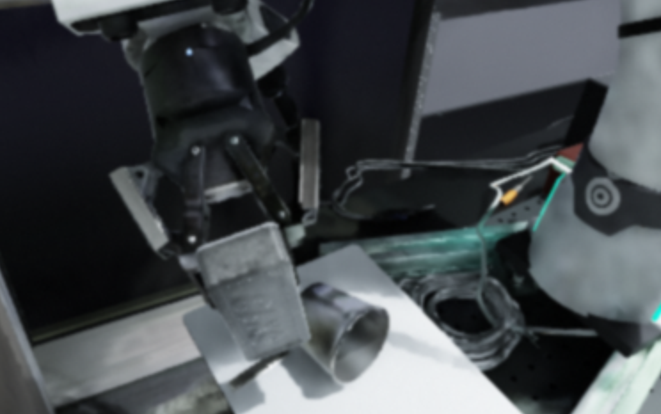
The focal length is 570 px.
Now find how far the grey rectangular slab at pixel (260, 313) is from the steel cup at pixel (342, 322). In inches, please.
4.1
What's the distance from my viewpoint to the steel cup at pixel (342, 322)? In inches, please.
17.5
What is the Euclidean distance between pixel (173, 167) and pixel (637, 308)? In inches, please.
17.2
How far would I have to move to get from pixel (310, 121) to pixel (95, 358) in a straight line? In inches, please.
50.1
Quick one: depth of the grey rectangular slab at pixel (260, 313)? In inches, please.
14.1
